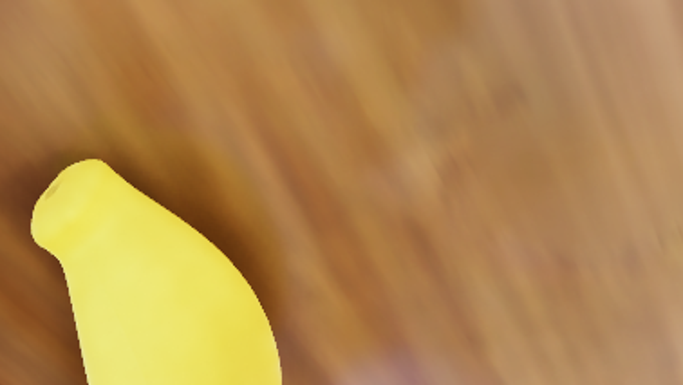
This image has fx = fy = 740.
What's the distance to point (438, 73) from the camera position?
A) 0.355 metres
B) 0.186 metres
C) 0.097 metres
C
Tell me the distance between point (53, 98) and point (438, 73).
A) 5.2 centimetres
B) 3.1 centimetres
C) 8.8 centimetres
A
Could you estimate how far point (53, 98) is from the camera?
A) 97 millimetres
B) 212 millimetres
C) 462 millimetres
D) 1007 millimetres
A
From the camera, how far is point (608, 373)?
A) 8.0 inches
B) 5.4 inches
B
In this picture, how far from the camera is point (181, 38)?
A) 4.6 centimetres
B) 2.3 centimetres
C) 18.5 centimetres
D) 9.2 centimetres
D
